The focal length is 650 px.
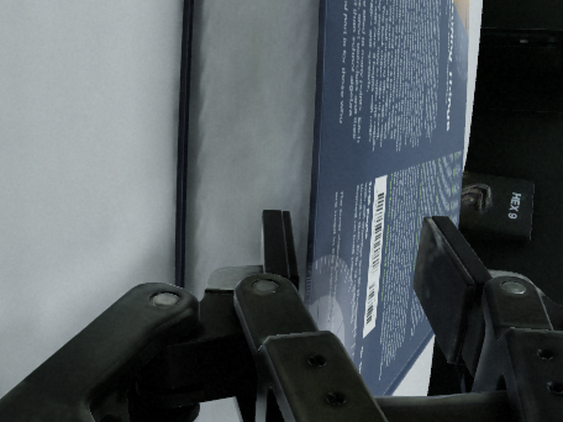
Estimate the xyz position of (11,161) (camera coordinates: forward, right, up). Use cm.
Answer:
(12.7, -5.6, 1.0)

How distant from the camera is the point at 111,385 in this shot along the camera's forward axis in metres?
0.094

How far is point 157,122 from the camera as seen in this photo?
6.79 inches

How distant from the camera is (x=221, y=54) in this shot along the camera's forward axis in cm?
17.3

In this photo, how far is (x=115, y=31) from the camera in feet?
0.497

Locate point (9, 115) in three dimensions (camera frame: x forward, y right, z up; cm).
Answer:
(12.4, -5.6, 1.9)

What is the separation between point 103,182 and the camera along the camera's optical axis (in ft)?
0.508

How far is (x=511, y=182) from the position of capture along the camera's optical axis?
3.105 ft

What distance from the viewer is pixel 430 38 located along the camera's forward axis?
26.5 centimetres

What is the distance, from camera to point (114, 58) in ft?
0.500

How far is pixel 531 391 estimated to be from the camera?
8.7cm

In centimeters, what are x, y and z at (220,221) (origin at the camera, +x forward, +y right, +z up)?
(18.0, -1.7, -0.3)
